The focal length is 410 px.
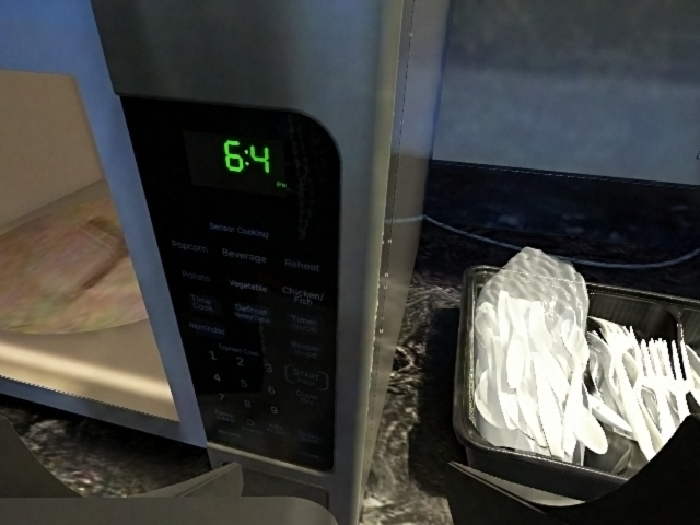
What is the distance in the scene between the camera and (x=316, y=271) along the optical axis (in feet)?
0.549

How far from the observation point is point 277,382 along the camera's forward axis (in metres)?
0.211

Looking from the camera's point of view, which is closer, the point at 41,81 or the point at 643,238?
the point at 41,81

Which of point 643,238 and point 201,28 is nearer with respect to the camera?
point 201,28

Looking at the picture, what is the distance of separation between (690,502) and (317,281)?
0.439 ft

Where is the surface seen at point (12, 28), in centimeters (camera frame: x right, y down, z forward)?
(-14.7, -10.1, 17.7)

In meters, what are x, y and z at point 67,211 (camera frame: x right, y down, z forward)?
(-0.407, -0.073, 0.587)

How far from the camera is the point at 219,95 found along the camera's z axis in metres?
0.136

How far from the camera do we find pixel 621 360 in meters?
0.398

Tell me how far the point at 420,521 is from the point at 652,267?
53.8cm

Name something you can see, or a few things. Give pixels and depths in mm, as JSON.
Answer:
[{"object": "plastic utensil", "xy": [608, 373], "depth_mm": 384}]

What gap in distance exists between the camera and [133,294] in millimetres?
440

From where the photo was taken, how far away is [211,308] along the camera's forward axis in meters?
0.194

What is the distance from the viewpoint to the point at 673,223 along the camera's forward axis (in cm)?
64.6

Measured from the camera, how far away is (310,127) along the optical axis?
137 mm

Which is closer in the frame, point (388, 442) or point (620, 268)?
point (388, 442)

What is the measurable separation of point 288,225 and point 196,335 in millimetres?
88

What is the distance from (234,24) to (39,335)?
1.302 feet
